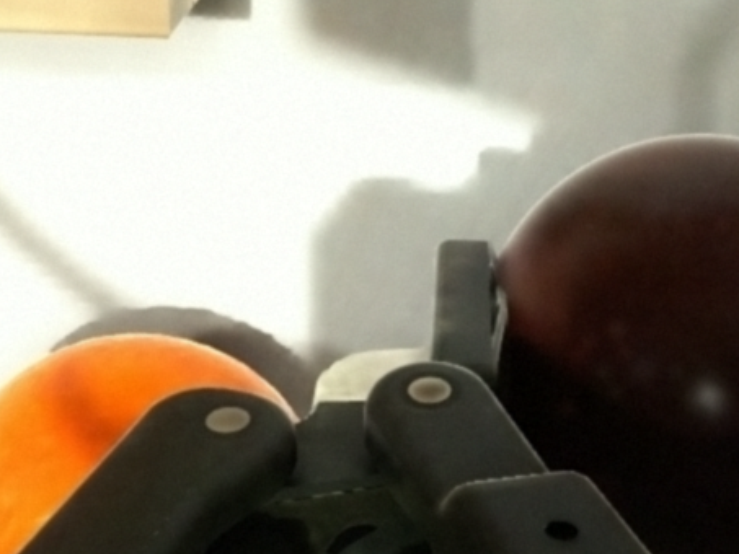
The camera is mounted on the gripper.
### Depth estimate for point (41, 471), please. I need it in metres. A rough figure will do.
0.22 m

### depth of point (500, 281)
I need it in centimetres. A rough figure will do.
15 cm

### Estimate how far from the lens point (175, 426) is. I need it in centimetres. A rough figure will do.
12 cm

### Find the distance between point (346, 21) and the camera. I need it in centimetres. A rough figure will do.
24 cm

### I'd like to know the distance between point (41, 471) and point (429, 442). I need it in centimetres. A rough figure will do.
12 cm

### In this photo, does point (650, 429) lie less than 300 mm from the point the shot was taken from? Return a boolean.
true

